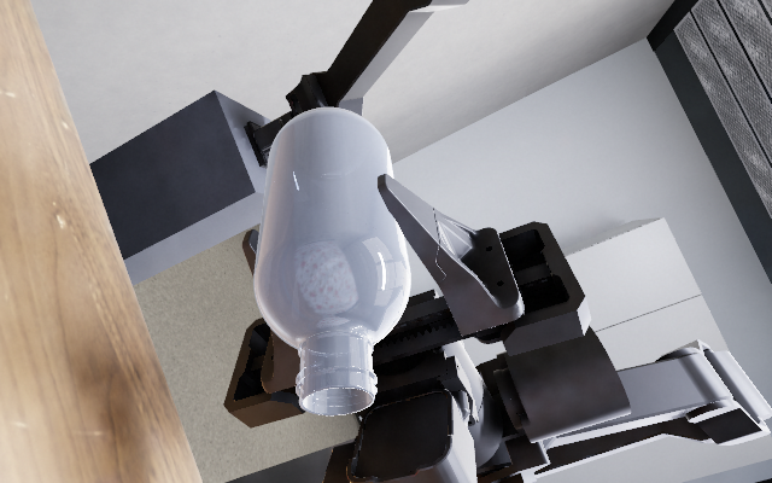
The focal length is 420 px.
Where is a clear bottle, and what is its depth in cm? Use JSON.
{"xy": [327, 222], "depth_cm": 14.9}
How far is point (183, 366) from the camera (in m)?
1.442
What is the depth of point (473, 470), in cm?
18.5
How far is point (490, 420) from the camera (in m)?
0.260
